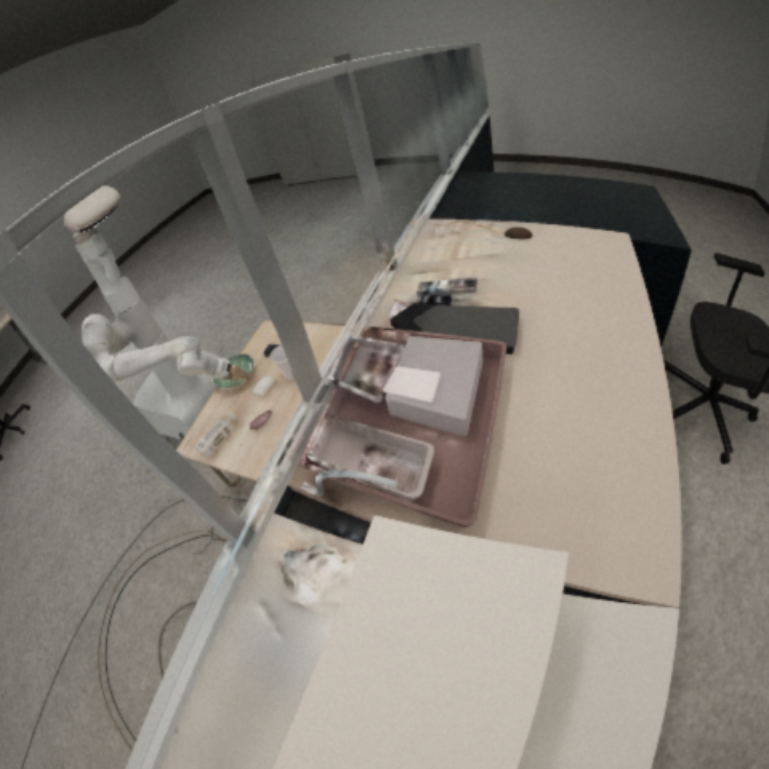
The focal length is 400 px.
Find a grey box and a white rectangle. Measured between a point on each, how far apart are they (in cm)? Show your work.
Grey box: at (455, 404), depth ≈ 82.6 cm
White rectangle: at (412, 385), depth ≈ 87.7 cm
Difference across the image ≈ 9.7 cm
Depth difference = 87.7 − 82.6 = 5.1 cm
Total distance = √(difference across the image² + depth difference²) = √(9.7² + 5.1²) = 11.0 cm
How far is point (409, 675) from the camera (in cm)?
39.4
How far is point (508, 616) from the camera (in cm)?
42.2
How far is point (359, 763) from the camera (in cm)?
32.1
